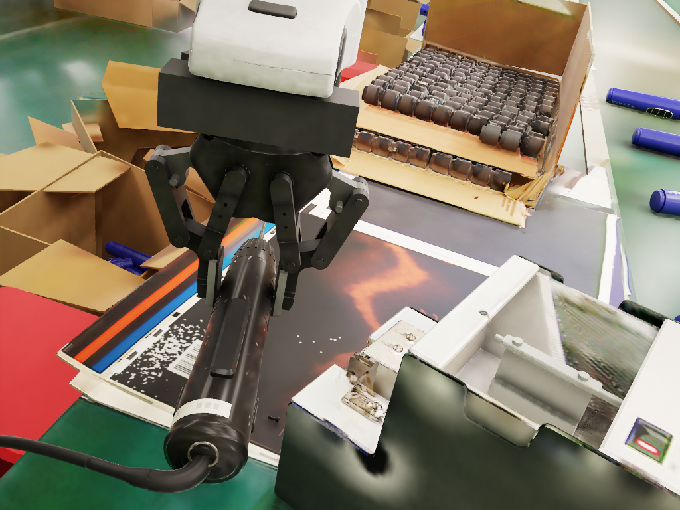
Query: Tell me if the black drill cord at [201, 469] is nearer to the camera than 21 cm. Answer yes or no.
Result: No
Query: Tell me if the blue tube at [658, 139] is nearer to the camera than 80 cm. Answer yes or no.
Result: No
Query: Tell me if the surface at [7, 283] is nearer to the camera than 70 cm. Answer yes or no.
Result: No
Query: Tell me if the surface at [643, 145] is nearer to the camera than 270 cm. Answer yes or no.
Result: Yes
